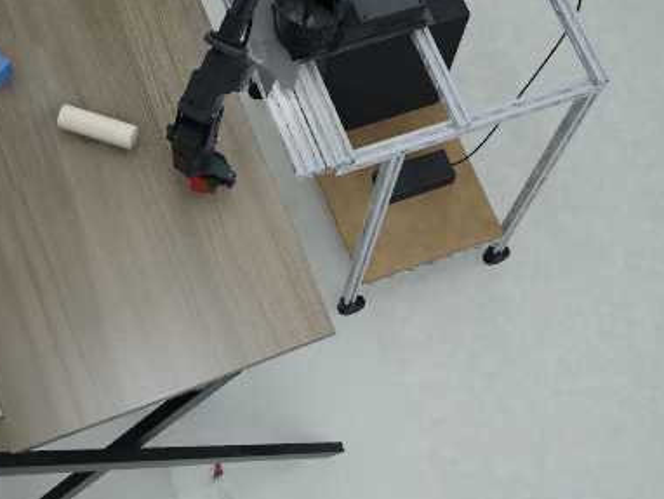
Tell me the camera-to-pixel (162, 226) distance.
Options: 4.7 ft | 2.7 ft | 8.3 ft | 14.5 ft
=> 4.7 ft
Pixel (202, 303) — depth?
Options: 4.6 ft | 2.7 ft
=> 4.6 ft
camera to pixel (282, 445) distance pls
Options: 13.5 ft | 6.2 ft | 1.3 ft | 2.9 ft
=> 6.2 ft
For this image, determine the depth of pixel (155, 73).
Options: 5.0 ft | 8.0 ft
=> 5.0 ft
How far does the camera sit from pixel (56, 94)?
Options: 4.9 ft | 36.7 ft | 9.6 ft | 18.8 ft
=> 4.9 ft
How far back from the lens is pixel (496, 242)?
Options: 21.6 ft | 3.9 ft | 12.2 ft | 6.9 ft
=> 6.9 ft
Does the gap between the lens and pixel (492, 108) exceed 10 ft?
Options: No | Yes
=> No
